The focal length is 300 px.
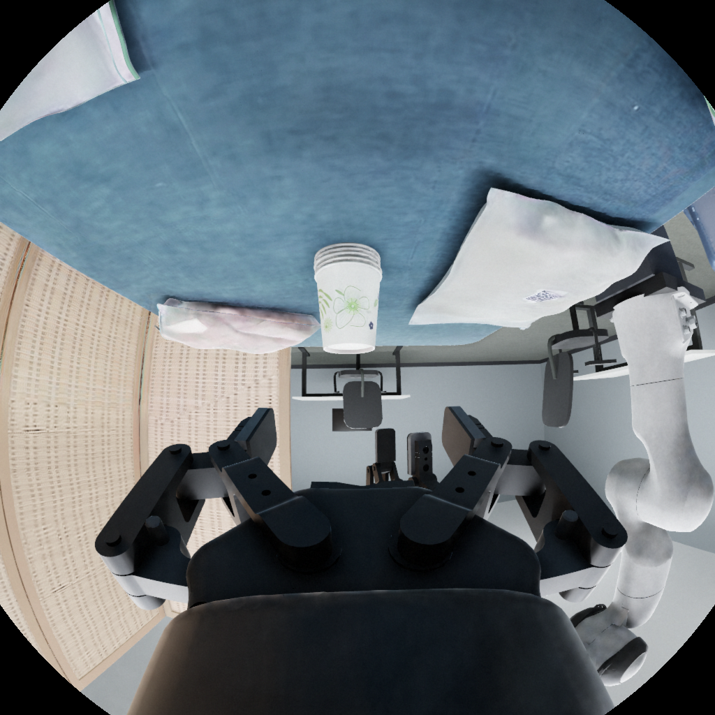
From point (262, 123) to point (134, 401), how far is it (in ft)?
2.960

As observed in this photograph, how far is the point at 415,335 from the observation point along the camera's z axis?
66.8 centimetres

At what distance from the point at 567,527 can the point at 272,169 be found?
0.246m

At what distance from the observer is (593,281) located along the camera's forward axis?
0.723 ft

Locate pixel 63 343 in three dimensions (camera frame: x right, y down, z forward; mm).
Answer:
(-695, -32, 463)

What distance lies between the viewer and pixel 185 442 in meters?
0.753

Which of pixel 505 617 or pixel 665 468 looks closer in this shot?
pixel 505 617

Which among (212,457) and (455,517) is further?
(212,457)

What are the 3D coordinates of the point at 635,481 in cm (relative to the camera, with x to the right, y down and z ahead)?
(47.1, 21.0, 32.1)

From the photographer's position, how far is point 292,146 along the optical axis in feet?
0.522

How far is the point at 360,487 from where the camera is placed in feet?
0.272

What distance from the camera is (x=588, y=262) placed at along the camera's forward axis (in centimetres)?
20.4

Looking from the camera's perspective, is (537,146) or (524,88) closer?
(524,88)

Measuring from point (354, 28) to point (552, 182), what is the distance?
0.183m

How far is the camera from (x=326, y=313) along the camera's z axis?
0.288m

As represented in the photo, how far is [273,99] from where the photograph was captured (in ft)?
0.392

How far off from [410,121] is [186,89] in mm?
134
